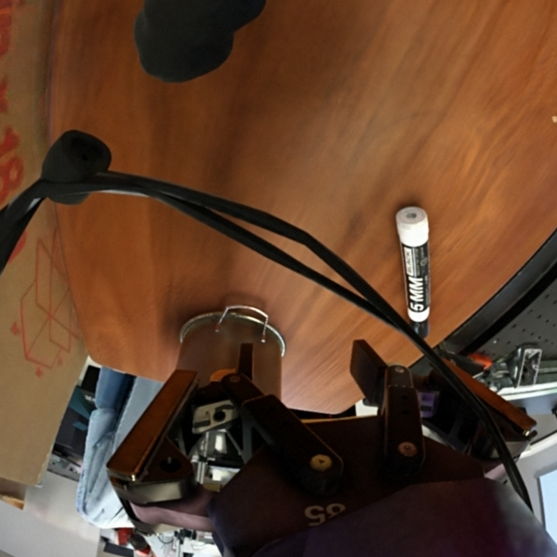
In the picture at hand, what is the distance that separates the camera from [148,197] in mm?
157

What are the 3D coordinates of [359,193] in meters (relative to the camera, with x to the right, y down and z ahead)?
(0.045, -0.047, 0.156)

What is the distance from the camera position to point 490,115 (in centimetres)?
11.4

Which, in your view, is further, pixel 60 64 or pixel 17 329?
pixel 17 329

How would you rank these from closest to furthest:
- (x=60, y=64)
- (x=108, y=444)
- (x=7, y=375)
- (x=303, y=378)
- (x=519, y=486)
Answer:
(x=519, y=486) < (x=60, y=64) < (x=7, y=375) < (x=303, y=378) < (x=108, y=444)

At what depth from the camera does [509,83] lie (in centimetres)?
9.9

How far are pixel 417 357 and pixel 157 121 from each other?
0.968 feet

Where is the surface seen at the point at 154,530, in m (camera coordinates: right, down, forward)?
(-0.036, 0.074, 0.059)

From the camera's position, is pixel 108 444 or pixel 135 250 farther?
pixel 108 444

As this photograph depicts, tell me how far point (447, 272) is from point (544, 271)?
0.453ft

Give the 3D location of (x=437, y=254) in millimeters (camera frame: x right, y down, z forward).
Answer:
(108, -18, 183)

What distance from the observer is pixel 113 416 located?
1.721 feet

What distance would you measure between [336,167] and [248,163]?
0.148 ft

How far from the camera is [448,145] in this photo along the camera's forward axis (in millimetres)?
131

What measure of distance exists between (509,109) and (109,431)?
2.495 ft

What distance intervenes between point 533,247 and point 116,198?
0.295 metres

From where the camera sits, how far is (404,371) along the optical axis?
12.1 centimetres

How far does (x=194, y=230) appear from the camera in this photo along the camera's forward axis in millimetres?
175

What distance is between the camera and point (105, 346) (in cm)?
27.4

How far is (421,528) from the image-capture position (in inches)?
1.12

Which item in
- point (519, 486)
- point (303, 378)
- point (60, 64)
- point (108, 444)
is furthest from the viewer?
point (108, 444)

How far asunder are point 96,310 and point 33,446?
154mm
